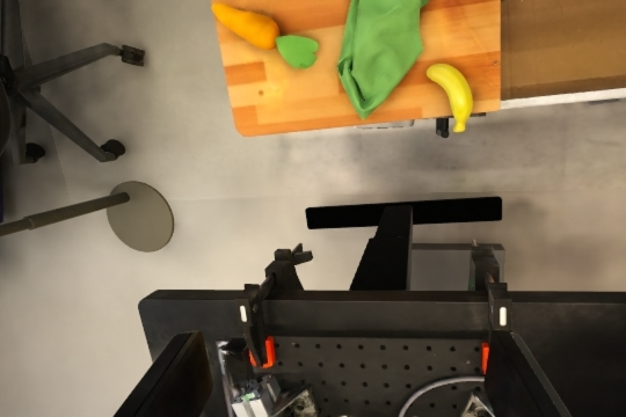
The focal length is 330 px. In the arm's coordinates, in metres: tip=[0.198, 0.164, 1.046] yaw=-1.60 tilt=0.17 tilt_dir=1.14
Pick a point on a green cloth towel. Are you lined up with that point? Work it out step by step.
Green cloth towel: pixel (378, 50)
Going straight down, the gripper lands at: (410, 139)
Error right in the picture: about -0.036 m
Error up in the picture: about 0.152 m
Picture right, in the arm's axes = (cos(yaw), sin(yaw)) = (cos(-1.60), sin(-1.60)) = (-0.029, -1.000)
Picture up, in the arm's axes = (-sin(yaw), cos(yaw)) = (1.000, -0.029)
Move = error right * picture right + error up * picture up = -0.036 * (-0.029, -1.000) + 0.152 * (1.000, -0.029) = (0.153, 0.032) m
New position = tip + move = (0.198, 0.164) + (0.153, 0.032) = (0.351, 0.196) m
Distance to move = sqrt(0.153^2 + 0.032^2) = 0.156 m
Lined up (within 0.02 m)? 0.156 >= 0.02, so no
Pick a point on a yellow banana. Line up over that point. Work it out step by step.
Yellow banana: pixel (457, 95)
Going straight down, the gripper lands at: (410, 139)
Error right in the picture: about 0.067 m
Error up in the picture: about 0.095 m
Picture right, in the arm's axes = (cos(yaw), sin(yaw)) = (cos(-1.60), sin(-1.60)) = (-0.029, -1.000)
Picture up, in the arm's axes = (-sin(yaw), cos(yaw)) = (1.000, -0.029)
Move = error right * picture right + error up * picture up = 0.067 * (-0.029, -1.000) + 0.095 * (1.000, -0.029) = (0.093, -0.070) m
New position = tip + move = (0.198, 0.164) + (0.093, -0.070) = (0.291, 0.094) m
Distance to move = sqrt(0.093^2 + (-0.070)^2) = 0.116 m
Lined up to begin with (within 0.02 m)? 0.116 >= 0.02, so no
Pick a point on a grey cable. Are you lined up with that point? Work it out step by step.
Grey cable: pixel (448, 381)
Going straight down, the gripper lands at: (410, 139)
Error right in the picture: about 0.064 m
Error up in the picture: about -0.212 m
Picture right, in the arm's axes = (cos(yaw), sin(yaw)) = (cos(-1.60), sin(-1.60)) = (-0.029, -1.000)
Picture up, in the arm's axes = (-sin(yaw), cos(yaw)) = (1.000, -0.029)
Move = error right * picture right + error up * picture up = 0.064 * (-0.029, -1.000) + (-0.212) * (1.000, -0.029) = (-0.214, -0.058) m
New position = tip + move = (0.198, 0.164) + (-0.214, -0.058) = (-0.016, 0.106) m
Distance to move = sqrt((-0.214)^2 + (-0.058)^2) = 0.222 m
Lined up (within 0.02 m)? 0.222 >= 0.02, so no
